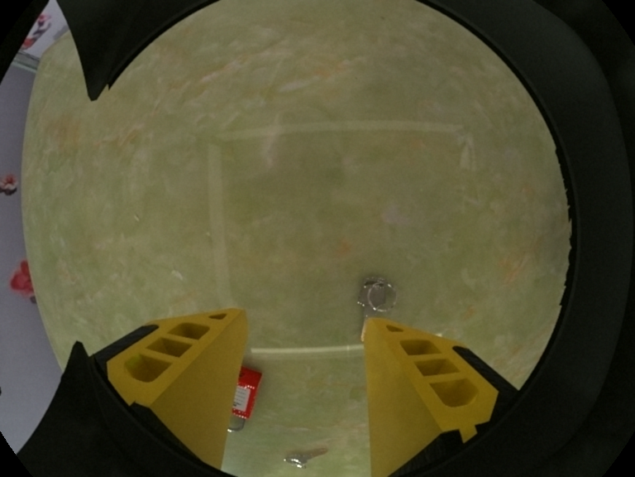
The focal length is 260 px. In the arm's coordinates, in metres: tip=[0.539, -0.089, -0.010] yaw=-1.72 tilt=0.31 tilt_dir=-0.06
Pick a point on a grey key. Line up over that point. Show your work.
Grey key: at (376, 297)
Going straight down, the gripper lands at: (315, 270)
Offset right in the image ≈ 0.045 m
Offset up in the image ≈ -0.017 m
Image right, in the arm's axes = (cos(yaw), sin(yaw)) = (cos(-1.72), sin(-1.72)) = (-0.149, -0.989)
Image up, in the arm's axes = (-sin(yaw), cos(yaw)) = (0.989, -0.149)
Move = offset right × image right + offset up × image up = 0.045 × (-0.149, -0.989) + (-0.017) × (0.989, -0.149) = (-0.024, -0.042) m
Goal = tip + move = (0.539, -0.089) + (-0.024, -0.042) = (0.515, -0.131) m
Distance to move = √((-0.024)² + (-0.042)²) = 0.048 m
Lined up to begin with (within 0.02 m)? 0.048 ≥ 0.02, so no
